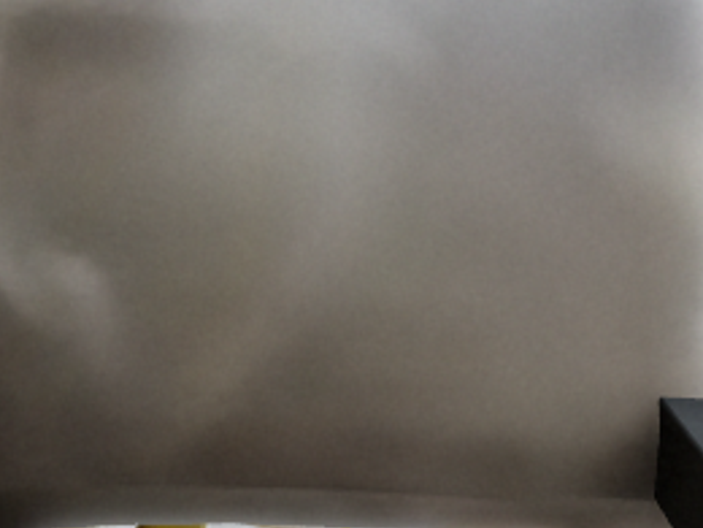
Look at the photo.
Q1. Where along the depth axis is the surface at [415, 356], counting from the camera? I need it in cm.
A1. 8.1cm

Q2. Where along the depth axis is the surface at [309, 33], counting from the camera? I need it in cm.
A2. 8.4cm

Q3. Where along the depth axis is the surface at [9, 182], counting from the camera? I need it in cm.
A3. 8.2cm

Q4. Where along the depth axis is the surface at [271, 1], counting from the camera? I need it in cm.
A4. 8.4cm

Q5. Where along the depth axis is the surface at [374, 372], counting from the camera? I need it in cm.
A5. 8.1cm

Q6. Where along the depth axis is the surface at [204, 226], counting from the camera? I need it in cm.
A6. 8.2cm

